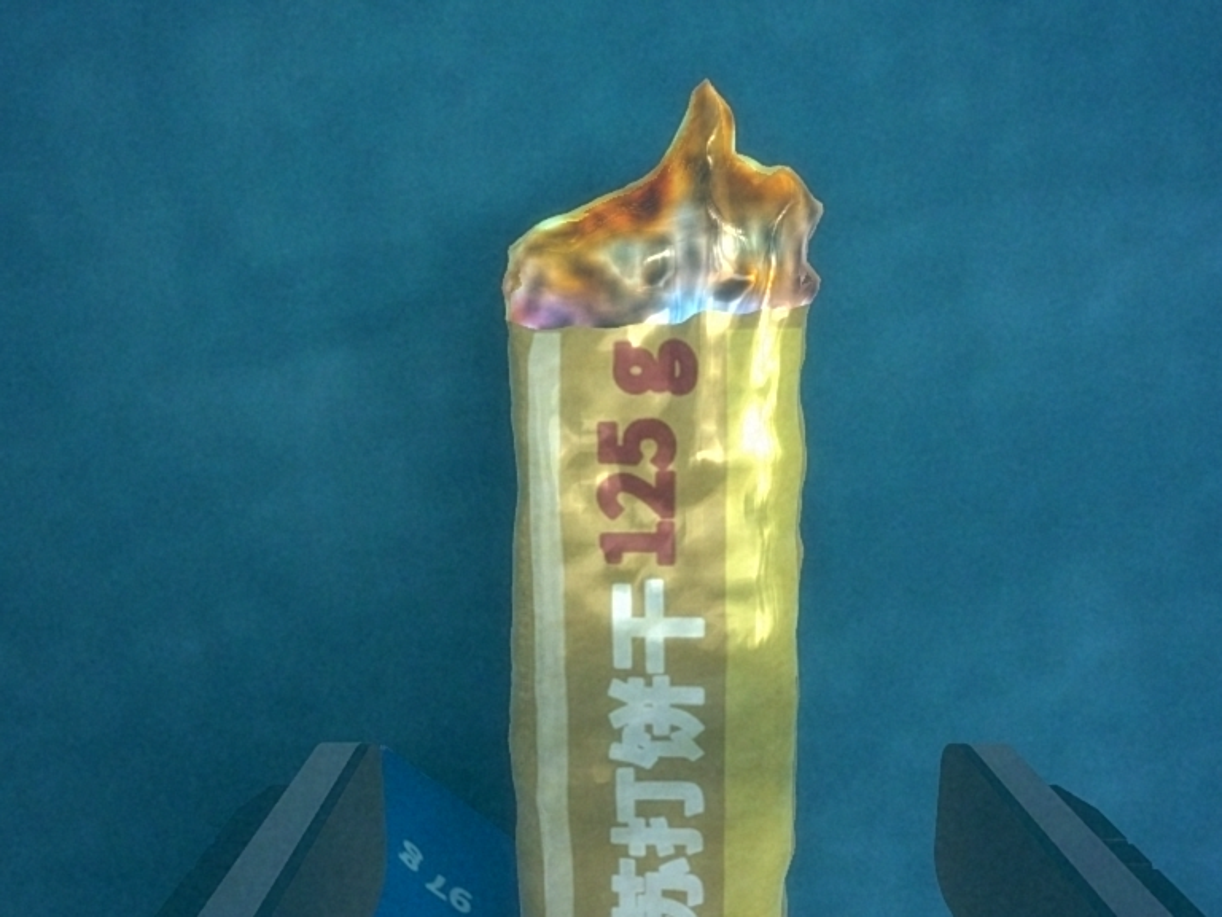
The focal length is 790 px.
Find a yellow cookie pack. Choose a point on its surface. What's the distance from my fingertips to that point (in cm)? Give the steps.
Where the fingertips would meet: at (659, 798), depth ≈ 10.7 cm
Yellow cookie pack: at (659, 558), depth ≈ 12.0 cm
Forward = object depth - fingertip depth = 12.0 - 10.7 = 1.3 cm
Right of the fingertips ≈ 0.1 cm
Down from the fingertips ≈ -3.1 cm
Total distance = √(forward² + right² + down²) = √(1.3² + 0.1² + (-3.1)²) = 3.4 cm
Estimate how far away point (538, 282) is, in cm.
11.6
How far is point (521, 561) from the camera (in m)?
0.123
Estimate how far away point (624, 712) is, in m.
0.124
